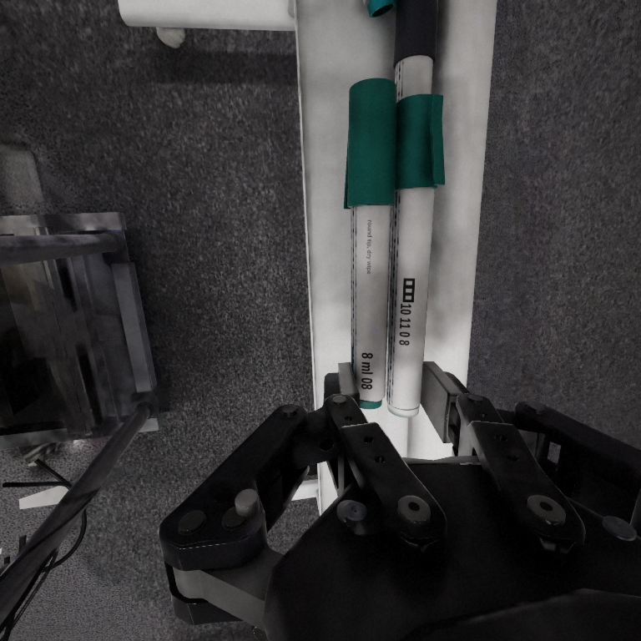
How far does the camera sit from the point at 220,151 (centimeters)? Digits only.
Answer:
85.5
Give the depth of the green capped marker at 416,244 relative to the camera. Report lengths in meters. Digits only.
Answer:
0.137
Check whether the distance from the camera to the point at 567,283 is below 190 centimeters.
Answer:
Yep.
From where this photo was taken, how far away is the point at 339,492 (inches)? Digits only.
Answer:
4.1
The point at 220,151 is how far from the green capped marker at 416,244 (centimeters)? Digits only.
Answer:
88.3
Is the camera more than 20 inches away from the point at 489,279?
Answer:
Yep.
